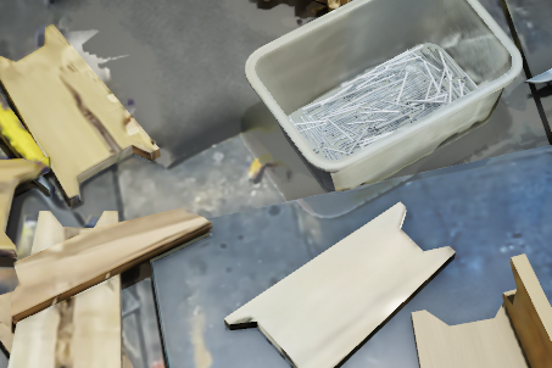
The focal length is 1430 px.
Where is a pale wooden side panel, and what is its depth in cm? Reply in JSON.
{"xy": [388, 267], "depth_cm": 101.5}
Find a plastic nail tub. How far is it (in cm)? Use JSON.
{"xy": [301, 61], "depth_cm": 108.7}
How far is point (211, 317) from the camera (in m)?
1.014
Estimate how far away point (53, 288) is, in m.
1.015
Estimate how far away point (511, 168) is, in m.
1.063
